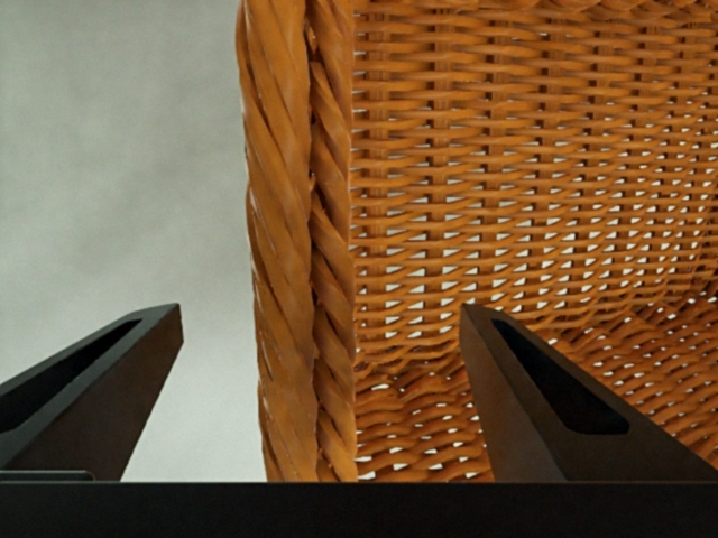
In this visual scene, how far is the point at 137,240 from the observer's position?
28.9 centimetres

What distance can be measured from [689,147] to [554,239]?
78 mm

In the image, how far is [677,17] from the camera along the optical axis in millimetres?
230

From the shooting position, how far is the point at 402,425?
20.3 centimetres

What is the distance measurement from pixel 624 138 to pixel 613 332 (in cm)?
8.0

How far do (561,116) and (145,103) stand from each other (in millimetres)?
176

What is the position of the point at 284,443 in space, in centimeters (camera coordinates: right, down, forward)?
(-1.3, 3.1, 11.1)

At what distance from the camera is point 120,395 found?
9.3cm

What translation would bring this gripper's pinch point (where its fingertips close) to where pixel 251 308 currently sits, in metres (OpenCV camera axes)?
(-0.049, 0.009, 0.206)

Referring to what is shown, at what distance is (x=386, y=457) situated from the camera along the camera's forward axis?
0.621 feet

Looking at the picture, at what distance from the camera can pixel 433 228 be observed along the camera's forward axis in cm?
20.4

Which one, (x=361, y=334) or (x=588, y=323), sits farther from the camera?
(x=588, y=323)

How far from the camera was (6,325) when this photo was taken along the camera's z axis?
0.273 m

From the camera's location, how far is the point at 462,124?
202 mm

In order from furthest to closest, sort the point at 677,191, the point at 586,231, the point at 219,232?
1. the point at 219,232
2. the point at 677,191
3. the point at 586,231

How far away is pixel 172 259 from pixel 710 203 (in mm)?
252

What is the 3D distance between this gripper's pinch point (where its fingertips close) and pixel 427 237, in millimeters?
94

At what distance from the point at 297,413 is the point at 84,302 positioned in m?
0.213

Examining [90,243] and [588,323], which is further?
[90,243]

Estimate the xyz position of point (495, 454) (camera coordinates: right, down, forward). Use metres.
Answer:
(0.021, 0.028, 0.093)

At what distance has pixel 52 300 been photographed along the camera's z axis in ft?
0.915

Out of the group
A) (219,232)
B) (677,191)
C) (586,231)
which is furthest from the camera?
(219,232)

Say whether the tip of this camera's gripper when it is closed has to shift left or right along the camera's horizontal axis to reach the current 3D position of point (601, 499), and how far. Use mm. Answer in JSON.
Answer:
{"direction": "right", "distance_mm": 23}

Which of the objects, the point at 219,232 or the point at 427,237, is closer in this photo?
the point at 427,237

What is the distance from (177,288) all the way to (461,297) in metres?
0.151

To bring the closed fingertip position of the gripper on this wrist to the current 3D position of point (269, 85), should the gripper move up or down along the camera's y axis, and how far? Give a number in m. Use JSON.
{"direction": "up", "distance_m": 0.040}

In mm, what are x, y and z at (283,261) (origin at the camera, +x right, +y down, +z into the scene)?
(-12, -1, 99)
